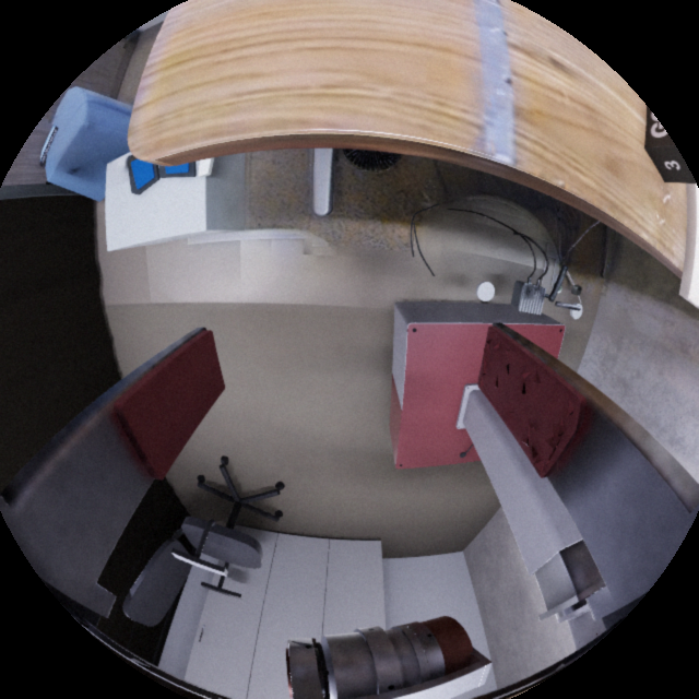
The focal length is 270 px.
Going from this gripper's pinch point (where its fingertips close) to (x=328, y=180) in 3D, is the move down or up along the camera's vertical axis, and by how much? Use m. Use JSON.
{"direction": "up", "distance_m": 0.592}

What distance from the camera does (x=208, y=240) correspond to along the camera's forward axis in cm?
90.6

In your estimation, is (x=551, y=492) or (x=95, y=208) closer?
(x=551, y=492)

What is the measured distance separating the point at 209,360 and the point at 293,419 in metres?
1.237

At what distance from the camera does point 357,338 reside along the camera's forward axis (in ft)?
3.489

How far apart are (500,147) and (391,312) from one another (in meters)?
0.932

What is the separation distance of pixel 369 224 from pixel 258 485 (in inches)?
62.59

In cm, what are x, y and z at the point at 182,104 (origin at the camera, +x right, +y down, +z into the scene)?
(-9.3, -13.6, 8.0)

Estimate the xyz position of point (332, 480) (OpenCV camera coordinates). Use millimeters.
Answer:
(-99, 761, 1417)

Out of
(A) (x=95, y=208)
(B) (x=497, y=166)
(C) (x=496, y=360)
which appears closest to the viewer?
(C) (x=496, y=360)

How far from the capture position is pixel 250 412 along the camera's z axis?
4.039ft

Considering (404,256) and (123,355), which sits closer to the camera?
(404,256)

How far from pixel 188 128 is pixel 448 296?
3.345ft

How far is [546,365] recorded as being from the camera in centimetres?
4.8

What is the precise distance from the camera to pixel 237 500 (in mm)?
1372

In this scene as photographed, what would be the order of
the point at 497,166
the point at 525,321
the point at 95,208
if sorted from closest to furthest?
the point at 497,166
the point at 525,321
the point at 95,208

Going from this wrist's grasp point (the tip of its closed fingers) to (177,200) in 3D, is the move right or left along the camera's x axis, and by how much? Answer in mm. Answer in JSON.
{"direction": "left", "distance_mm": 506}

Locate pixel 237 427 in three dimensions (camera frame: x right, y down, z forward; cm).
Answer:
(-59.2, 41.3, 127.8)

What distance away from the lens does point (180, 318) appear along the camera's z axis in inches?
40.95

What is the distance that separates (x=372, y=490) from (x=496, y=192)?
1.672m

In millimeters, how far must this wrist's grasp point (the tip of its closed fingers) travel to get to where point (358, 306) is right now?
949

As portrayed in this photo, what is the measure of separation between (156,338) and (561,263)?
6.434 ft

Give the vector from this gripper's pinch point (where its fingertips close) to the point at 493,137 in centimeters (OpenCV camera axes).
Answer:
(7.3, -11.0, 1.1)

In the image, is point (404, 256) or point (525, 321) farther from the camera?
point (404, 256)

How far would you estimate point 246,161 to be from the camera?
2.561 ft

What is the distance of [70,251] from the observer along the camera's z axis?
0.689m

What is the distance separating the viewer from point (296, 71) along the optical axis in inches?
3.07
